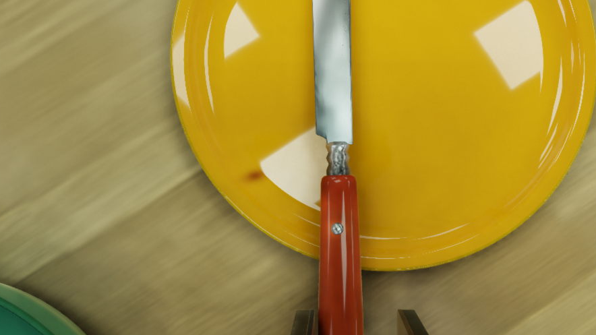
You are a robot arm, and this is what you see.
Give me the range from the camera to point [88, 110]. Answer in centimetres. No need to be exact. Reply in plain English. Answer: Point [88, 110] appears at a camera distance of 16 centimetres.
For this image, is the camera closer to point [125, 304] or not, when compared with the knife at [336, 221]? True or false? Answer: False
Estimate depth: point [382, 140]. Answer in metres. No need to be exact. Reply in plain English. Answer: The camera is separated from point [382, 140] by 0.15 metres.
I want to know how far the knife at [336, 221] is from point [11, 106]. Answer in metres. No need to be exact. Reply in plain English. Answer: As the crow flies, the knife at [336, 221] to point [11, 106] is 0.15 metres.
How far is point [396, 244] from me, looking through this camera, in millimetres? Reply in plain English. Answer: Point [396, 244] appears at a camera distance of 146 millimetres.
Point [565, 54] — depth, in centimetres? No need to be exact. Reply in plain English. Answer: The camera sees point [565, 54] at a depth of 14 centimetres.
